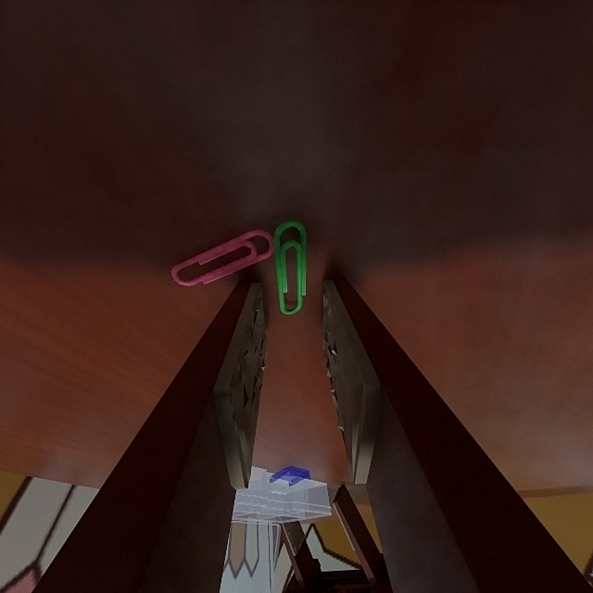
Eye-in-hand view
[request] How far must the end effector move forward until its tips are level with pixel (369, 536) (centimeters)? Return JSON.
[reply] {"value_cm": 4.7}
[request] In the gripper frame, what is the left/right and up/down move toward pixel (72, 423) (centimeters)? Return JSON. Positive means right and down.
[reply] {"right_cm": -11.1, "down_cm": 7.4}
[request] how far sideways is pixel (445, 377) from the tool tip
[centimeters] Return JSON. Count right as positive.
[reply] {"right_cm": 6.6}
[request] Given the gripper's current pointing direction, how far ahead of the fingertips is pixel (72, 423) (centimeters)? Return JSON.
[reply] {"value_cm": 2.6}
